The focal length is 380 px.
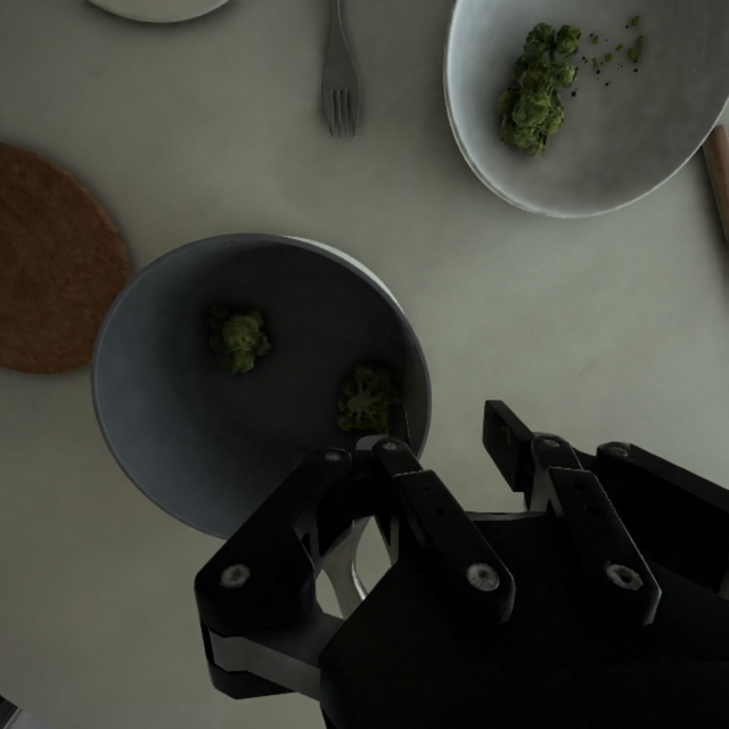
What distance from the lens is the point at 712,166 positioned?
0.940ft

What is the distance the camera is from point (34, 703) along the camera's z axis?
0.480 m

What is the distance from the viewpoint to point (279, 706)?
1.581 ft

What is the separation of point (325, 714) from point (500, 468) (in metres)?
0.103

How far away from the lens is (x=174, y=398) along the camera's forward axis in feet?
0.996

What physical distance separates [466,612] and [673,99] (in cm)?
35.0

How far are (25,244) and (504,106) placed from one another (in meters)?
0.377

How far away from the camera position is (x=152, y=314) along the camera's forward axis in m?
0.254

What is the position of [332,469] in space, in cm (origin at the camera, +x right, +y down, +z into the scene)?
(-1.0, 3.1, 11.2)

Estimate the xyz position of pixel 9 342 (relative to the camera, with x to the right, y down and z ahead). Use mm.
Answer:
(-306, -19, 328)

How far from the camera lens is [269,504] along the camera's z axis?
97 millimetres

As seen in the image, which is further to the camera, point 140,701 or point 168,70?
point 140,701

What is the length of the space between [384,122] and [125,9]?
18.7cm

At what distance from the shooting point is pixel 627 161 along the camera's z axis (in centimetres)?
27.1

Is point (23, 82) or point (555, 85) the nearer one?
point (555, 85)

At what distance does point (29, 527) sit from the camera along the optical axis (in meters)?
0.397

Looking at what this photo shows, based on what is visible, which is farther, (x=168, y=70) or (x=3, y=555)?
(x=3, y=555)
